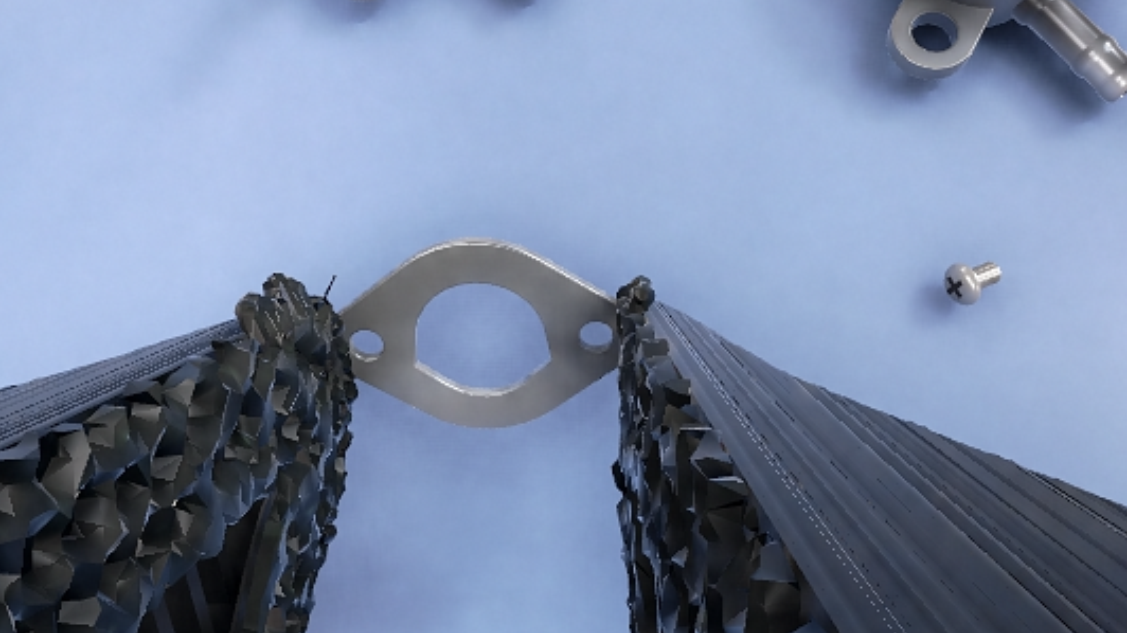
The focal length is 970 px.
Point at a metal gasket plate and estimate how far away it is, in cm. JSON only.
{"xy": [388, 373], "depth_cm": 9.7}
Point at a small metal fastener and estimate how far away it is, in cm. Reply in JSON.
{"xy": [958, 276], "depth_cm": 12.1}
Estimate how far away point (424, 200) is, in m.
0.134
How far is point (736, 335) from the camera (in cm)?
12.6
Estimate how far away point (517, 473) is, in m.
0.122
